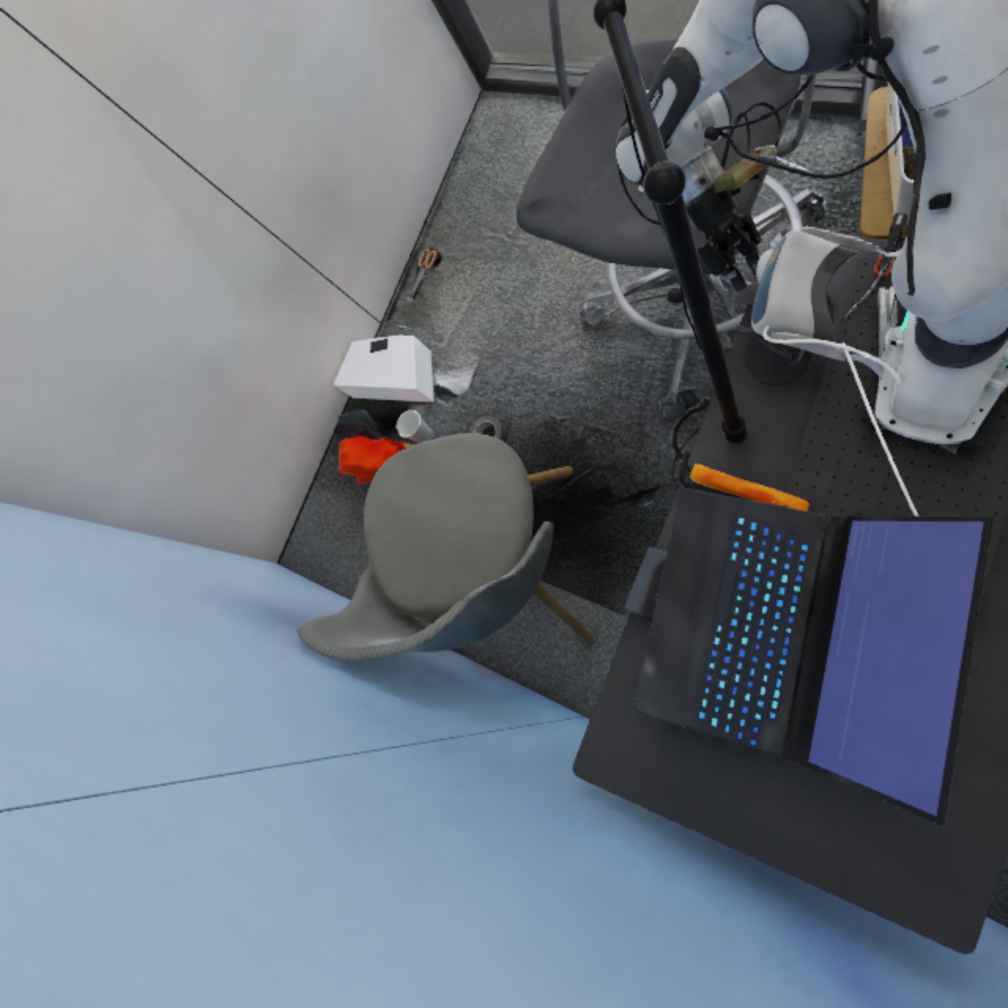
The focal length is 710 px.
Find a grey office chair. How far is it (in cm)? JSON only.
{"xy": [580, 210], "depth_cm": 149.8}
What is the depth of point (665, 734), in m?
1.188
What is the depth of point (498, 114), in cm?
260.4
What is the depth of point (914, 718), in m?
0.849
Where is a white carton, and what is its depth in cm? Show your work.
Location: (380, 366)
Edges: (340, 368), (431, 368)
Size in the image = 431 - 340 = 91 px
True size ≈ 31.9 cm
Distance from the camera = focal length · true size / size in the image = 710 · 31.9 / 91 = 248.9 cm
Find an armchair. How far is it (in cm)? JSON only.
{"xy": [473, 493], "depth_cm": 172.7}
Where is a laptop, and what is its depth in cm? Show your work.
Location: (878, 589)
Edges: (865, 791), (909, 515)
Size in the image = √((909 - 865)² + (791 - 515)²) = 279 px
True size ≈ 35.6 cm
Distance from the camera = focal length · true size / size in the image = 710 · 35.6 / 279 = 90.6 cm
